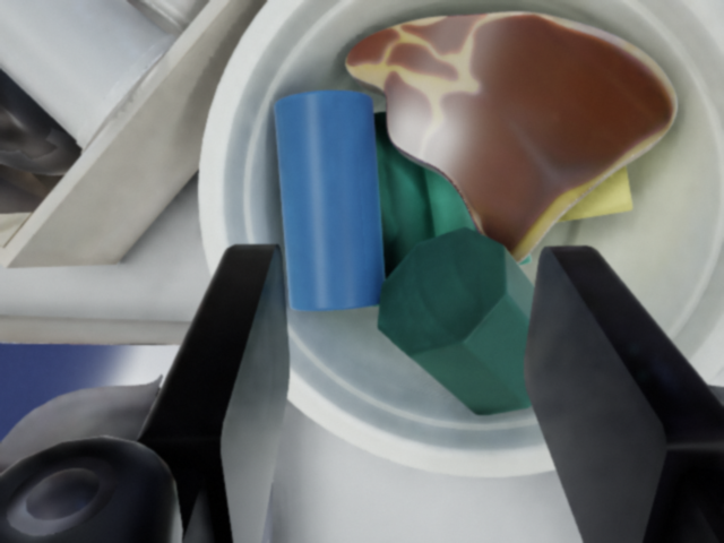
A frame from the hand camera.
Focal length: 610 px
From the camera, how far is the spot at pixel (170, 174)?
21.7 centimeters.
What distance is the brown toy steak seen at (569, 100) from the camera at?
16.7 centimeters.
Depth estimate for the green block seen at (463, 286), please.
15.6 centimeters.
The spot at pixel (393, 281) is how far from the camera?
17.4 centimeters.
